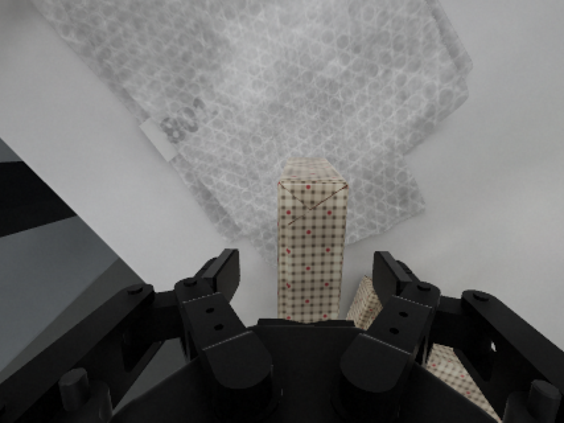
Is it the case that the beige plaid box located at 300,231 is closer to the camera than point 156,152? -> yes
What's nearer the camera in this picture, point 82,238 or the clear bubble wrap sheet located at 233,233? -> the clear bubble wrap sheet located at 233,233
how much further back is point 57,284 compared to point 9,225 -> 45.5 cm
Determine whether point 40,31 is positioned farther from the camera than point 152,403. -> yes
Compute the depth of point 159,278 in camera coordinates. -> 26.0 cm
